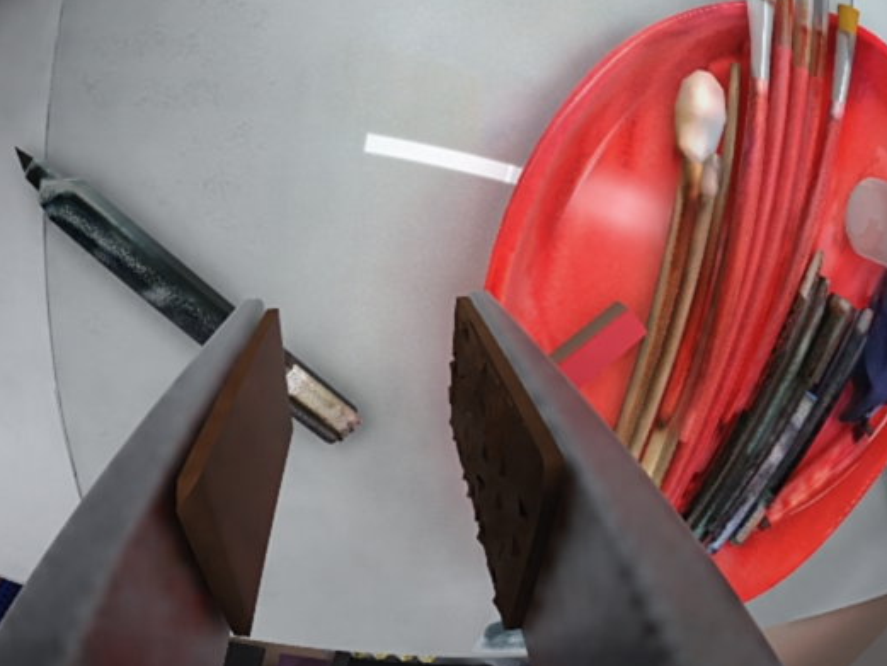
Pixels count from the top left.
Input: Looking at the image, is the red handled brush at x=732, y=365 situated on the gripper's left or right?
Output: right
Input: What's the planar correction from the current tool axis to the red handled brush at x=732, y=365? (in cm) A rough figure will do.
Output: right 13 centimeters, down 2 centimeters
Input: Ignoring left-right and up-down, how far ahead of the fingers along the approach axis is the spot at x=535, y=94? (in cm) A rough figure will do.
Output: 6 centimeters
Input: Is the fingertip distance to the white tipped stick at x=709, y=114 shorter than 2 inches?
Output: no
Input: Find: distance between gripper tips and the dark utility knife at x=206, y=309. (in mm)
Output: 70 millimeters
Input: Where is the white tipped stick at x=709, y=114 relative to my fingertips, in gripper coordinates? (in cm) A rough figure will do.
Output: right 9 centimeters, up 6 centimeters, forward 4 centimeters
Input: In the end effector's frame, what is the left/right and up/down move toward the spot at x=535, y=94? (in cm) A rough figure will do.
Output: right 5 centimeters, up 6 centimeters
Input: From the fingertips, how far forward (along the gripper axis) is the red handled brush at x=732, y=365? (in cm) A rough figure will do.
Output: 5 centimeters
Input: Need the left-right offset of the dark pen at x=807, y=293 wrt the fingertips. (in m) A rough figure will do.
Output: right 0.16 meters
